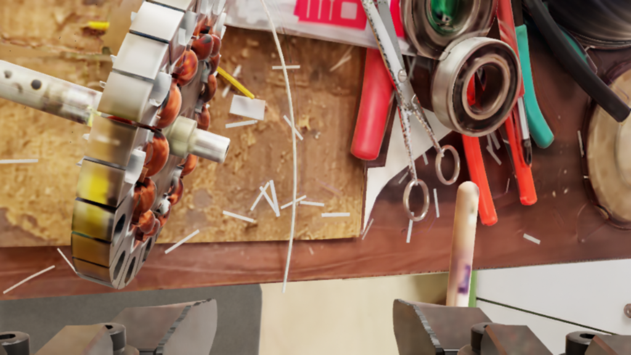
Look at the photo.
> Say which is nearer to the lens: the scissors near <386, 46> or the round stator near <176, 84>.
round stator
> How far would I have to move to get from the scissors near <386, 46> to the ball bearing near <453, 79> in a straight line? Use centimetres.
5.0
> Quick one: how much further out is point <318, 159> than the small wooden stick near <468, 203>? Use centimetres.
21.8
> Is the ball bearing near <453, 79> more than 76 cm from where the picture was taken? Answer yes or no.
No
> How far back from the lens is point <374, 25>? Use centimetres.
39.0
